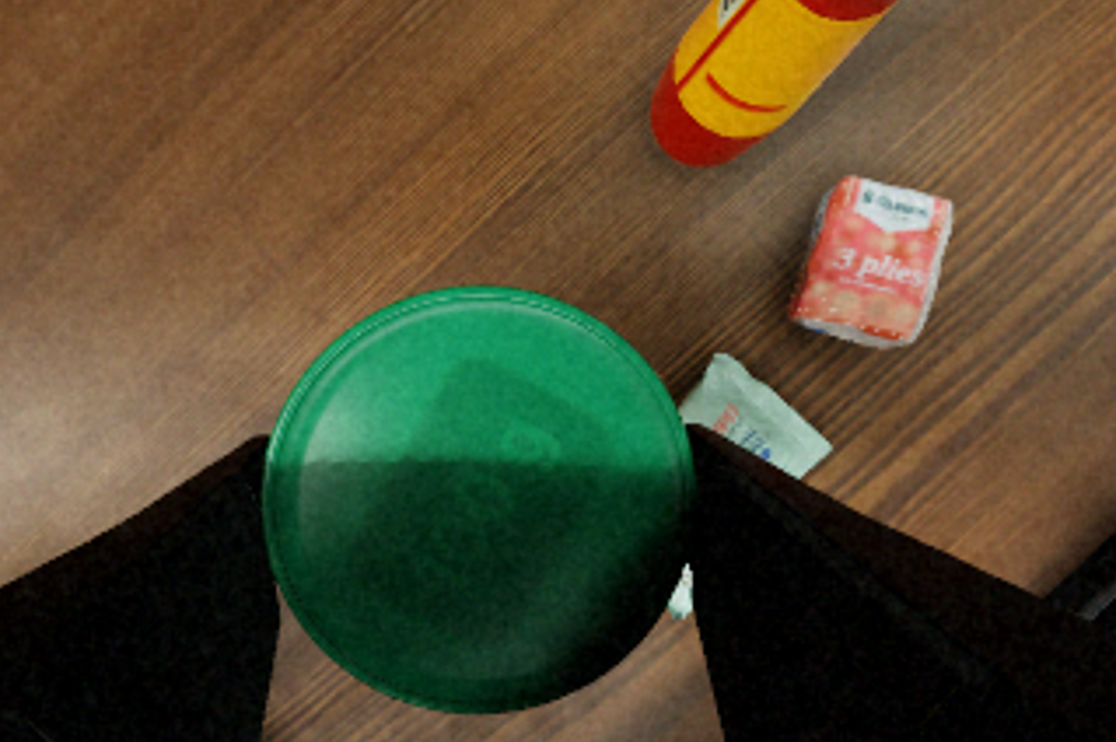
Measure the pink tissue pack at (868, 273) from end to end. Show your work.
True size ≈ 7.7 cm
Opposite edges: (849, 339), (895, 185)
Apparent size = √((895 - 849)² + (339 - 185)²) = 161 px
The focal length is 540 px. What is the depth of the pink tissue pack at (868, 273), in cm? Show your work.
Distance = focal length · true size / apparent size = 540 · 7.7 / 161 = 25.8 cm
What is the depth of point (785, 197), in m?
0.296
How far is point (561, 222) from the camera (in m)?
0.295
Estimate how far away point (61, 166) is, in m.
0.294
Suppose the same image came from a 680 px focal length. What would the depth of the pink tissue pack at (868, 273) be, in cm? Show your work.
Distance = focal length · true size / apparent size = 680 · 7.7 / 161 = 32.5 cm
